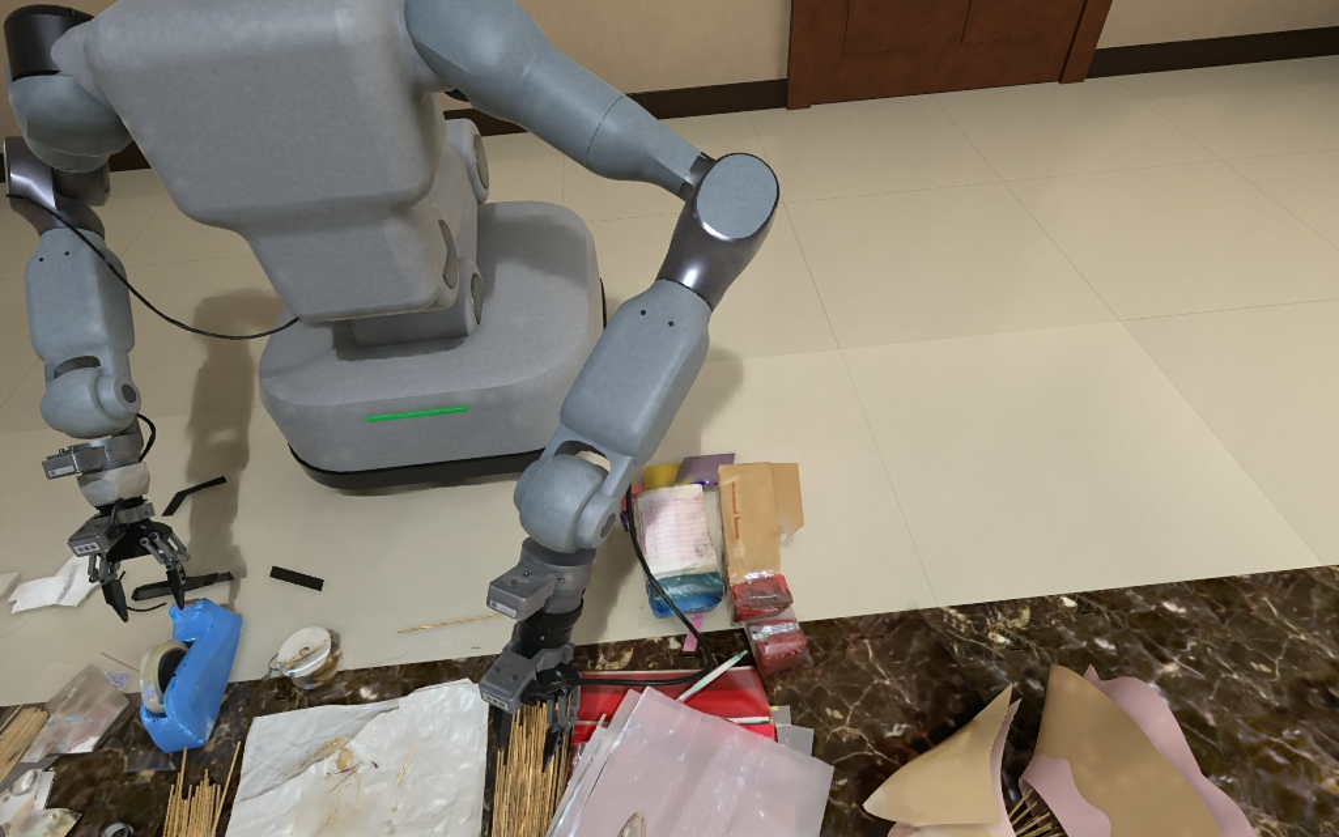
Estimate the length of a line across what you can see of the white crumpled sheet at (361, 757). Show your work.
Physical size ≈ 34.3 cm
Opposite edges: (243, 757), (486, 757)
Size in the image = 486 − 243 = 243 px
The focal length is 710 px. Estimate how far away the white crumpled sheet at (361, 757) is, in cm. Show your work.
Depth = focal length × physical size ÷ size in the image = 710 × 34.3 ÷ 243 = 100.2 cm
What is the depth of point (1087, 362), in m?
1.42
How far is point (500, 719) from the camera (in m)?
0.76
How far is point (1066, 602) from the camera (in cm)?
106.8
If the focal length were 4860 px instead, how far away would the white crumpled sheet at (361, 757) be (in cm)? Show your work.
Depth = focal length × physical size ÷ size in the image = 4860 × 34.3 ÷ 243 = 686.0 cm
